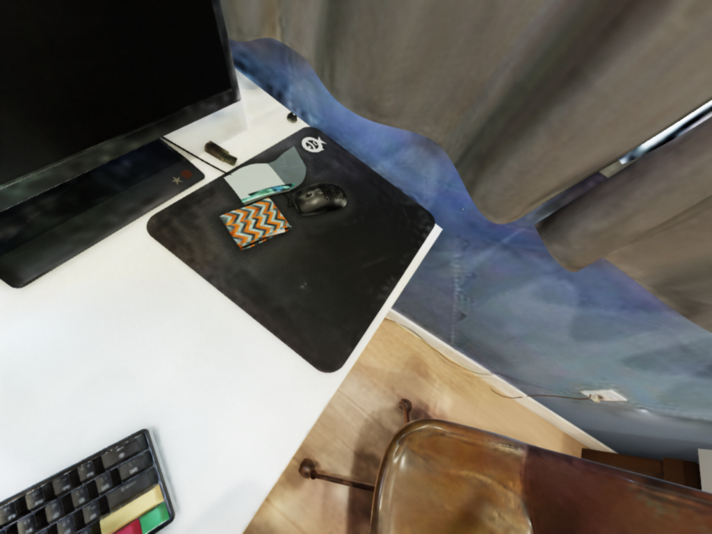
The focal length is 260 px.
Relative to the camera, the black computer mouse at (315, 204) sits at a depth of 51.6 cm.
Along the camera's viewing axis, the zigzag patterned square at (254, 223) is 47.1 cm out.
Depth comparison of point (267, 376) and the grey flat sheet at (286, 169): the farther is the grey flat sheet at (286, 169).
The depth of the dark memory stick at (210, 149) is 51.7 cm.
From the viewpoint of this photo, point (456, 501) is 62.7 cm away.
